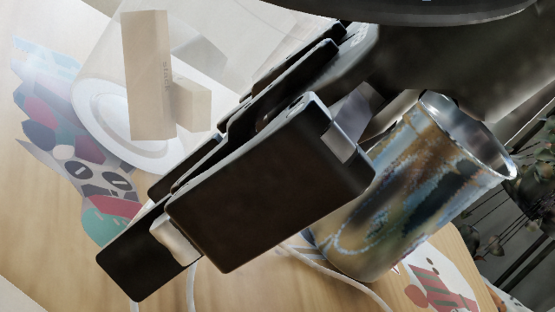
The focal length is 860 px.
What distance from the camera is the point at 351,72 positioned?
0.238 m

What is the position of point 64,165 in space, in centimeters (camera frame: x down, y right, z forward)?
(0.5, -11.2, 45.1)

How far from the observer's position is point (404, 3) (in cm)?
15.9

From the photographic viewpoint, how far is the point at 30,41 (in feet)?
1.718

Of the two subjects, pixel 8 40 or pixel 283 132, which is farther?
pixel 8 40

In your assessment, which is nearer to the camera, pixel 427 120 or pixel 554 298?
pixel 427 120

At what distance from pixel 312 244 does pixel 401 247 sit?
0.060 metres

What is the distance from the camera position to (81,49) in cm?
56.0

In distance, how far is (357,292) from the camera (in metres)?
0.569

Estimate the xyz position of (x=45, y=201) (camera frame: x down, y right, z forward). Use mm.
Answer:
(22, -113, 419)

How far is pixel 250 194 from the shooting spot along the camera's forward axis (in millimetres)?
230

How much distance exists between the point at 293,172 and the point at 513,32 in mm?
71

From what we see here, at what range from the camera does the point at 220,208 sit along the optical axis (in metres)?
0.236

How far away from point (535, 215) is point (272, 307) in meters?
1.513

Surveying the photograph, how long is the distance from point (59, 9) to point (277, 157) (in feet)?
1.317

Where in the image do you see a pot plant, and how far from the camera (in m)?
(540, 200), 1.891 m

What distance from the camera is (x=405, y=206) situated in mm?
541

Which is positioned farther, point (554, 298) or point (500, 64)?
point (554, 298)

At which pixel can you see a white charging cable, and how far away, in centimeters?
(297, 255), 54.4 centimeters
